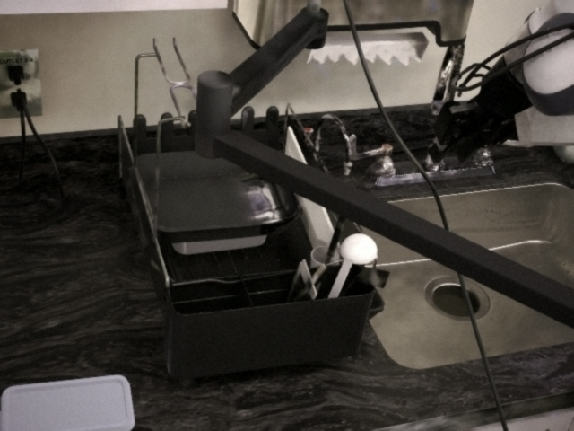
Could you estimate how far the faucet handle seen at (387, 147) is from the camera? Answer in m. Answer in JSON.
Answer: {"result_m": 1.57}
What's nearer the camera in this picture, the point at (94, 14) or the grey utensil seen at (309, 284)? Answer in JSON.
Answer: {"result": "grey utensil seen at (309, 284)"}
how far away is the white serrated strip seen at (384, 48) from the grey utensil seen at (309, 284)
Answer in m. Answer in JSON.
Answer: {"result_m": 0.43}
